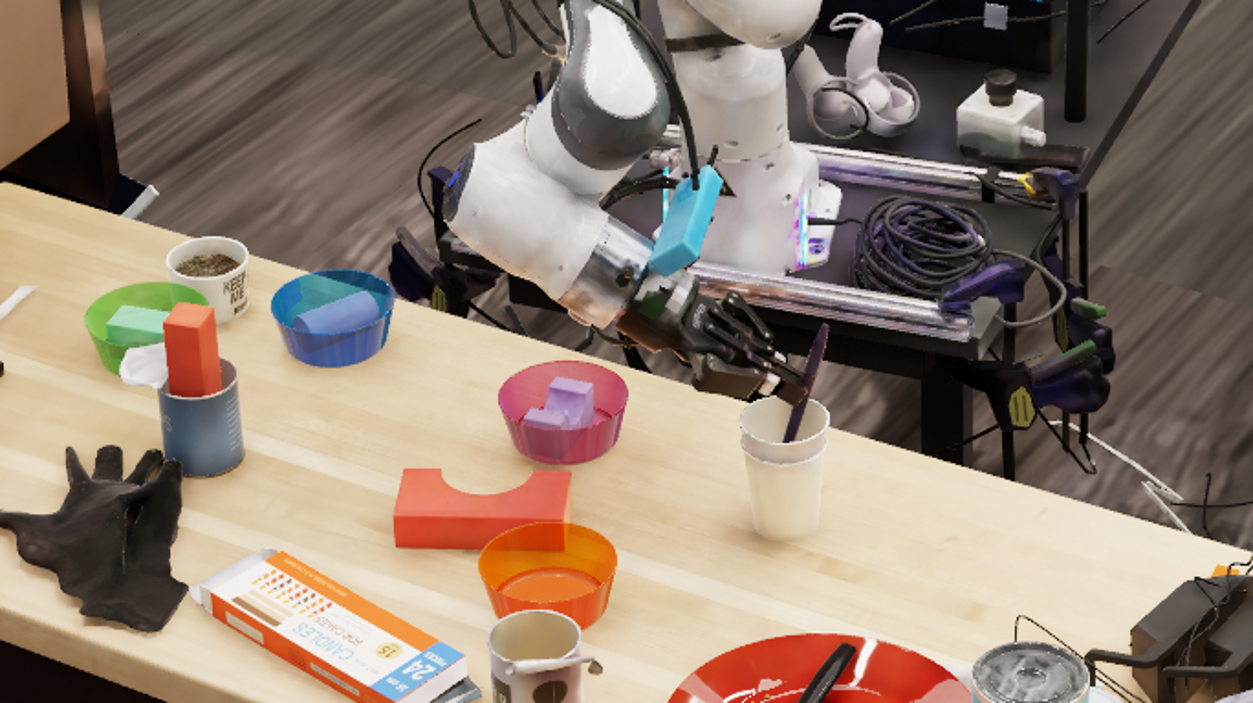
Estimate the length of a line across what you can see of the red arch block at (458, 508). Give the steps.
Actual size: about 15.5 cm
Edge pixels: (394, 508), (571, 508)
Apparent size = 571 - 394 = 177 px
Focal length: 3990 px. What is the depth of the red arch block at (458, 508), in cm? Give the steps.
Depth = focal length * actual size / apparent size = 3990 * 15.5 / 177 = 349.4 cm
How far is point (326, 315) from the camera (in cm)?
379.6
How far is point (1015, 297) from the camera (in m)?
3.94
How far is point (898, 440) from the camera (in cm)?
535.2
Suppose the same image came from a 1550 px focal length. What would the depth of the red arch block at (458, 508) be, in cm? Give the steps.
Depth = focal length * actual size / apparent size = 1550 * 15.5 / 177 = 135.7 cm
